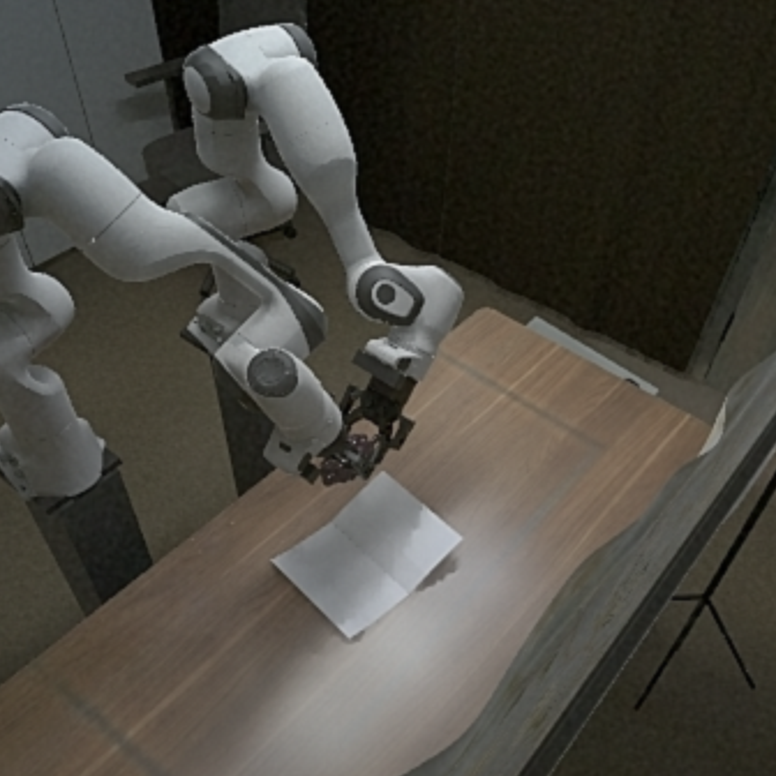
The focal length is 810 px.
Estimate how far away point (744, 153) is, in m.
2.493
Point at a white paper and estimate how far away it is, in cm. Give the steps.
Position in the image: (389, 564)
Edges: (314, 602), (417, 499)
Span in pixels = √((417 − 314)² + (602 − 499)²) = 146 px
True span ≈ 27.3 cm
Distance from the camera = focal length × true span ÷ span in pixels = 810 × 27.3 ÷ 146 = 151.5 cm
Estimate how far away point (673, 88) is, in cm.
250.5
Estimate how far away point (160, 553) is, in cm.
250.4
